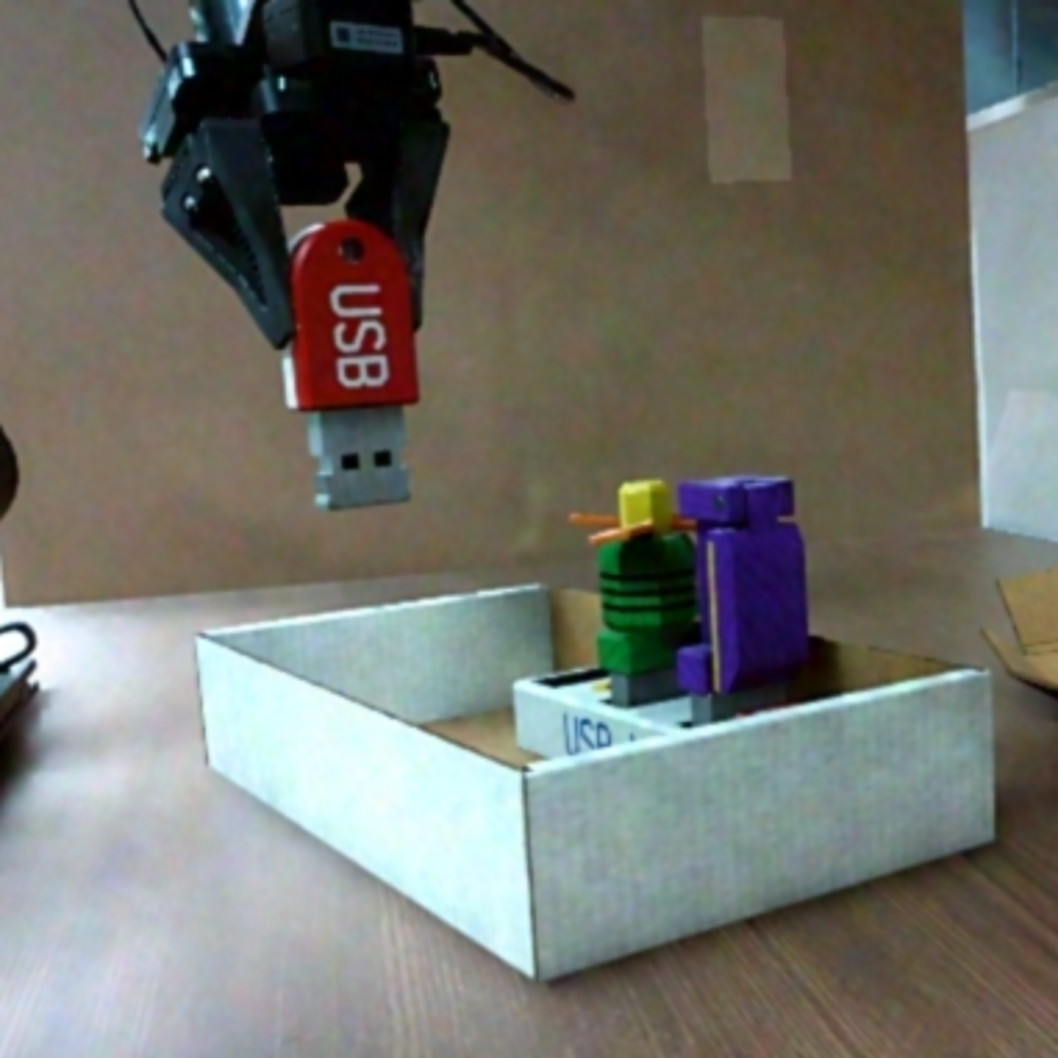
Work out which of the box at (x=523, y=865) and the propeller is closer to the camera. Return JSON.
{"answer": "box"}
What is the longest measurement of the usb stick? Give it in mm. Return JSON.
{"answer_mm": 107}
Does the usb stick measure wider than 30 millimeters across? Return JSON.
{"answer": true}
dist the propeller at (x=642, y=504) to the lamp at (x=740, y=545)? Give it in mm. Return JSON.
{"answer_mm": 70}
